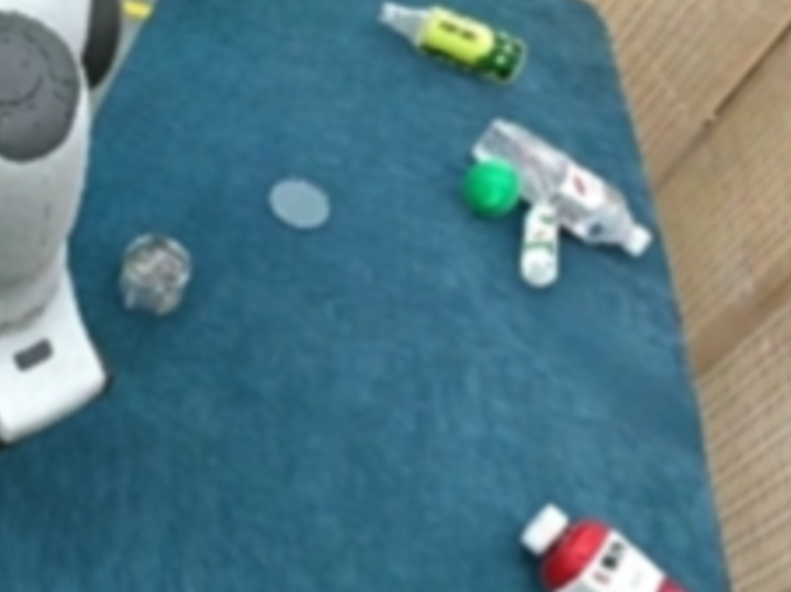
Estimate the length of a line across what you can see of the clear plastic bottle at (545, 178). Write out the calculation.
Physical span ≈ 21.3 cm
Endpoints: (483, 136), (632, 236)
Span in pixels = √((632 - 483)² + (236 - 136)²) = 179 px
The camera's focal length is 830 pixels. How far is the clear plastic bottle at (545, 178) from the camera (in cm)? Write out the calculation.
Distance from the camera = focal length × physical span / span in pixels = 830 × 21.3 / 179 = 98.8 cm
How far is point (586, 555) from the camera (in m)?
0.667
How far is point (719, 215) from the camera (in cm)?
158.3
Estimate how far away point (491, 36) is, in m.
1.048
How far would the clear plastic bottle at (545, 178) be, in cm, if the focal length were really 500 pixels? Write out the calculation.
Distance from the camera = focal length × physical span / span in pixels = 500 × 21.3 / 179 = 59.5 cm
